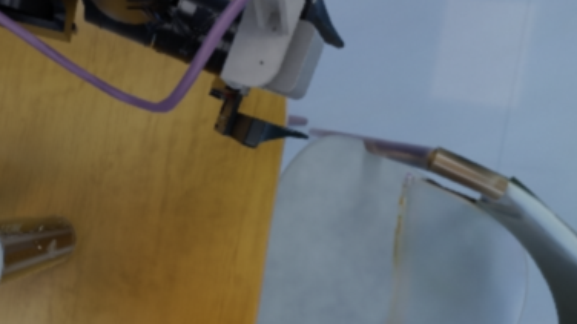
Input: Depth estimate for the shaker bottle at (x=36, y=247), please. [inches] Round it.
Output: 19
Input: Between the spot at (x=433, y=298) and the spot at (x=520, y=229), which is at greater depth?
Output: spot at (x=433, y=298)
Input: i need the depth for the spot at (x=408, y=198)
[inches] Round it.
Output: 27
Input: I'm trying to tell which is farther from the camera, the spot at (x=292, y=9) or the spot at (x=273, y=281).
Output: spot at (x=273, y=281)
Input: From the camera, how far is the spot at (x=405, y=258)? [inches] Round it.
Output: 27
Input: Tell me how far into the scene the spot at (x=346, y=177) sits, measured from the camera. [inches] Round it.
Output: 28
